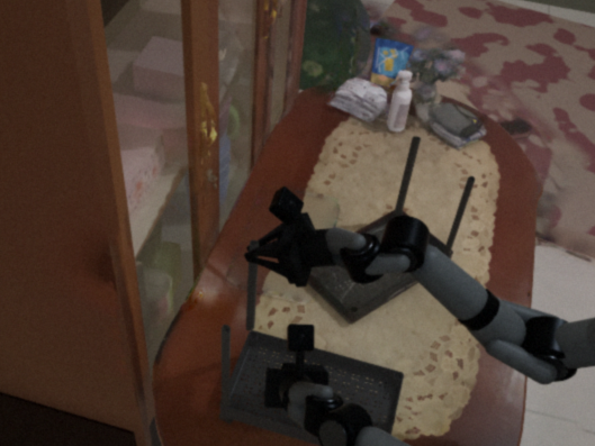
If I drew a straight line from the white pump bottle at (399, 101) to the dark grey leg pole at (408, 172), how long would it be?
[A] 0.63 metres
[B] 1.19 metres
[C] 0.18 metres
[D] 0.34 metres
[D] 0.34 metres
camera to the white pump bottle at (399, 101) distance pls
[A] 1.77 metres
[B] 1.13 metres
[A] 1.77 metres
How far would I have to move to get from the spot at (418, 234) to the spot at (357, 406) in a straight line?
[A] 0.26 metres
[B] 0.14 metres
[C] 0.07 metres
[A] 0.26 metres
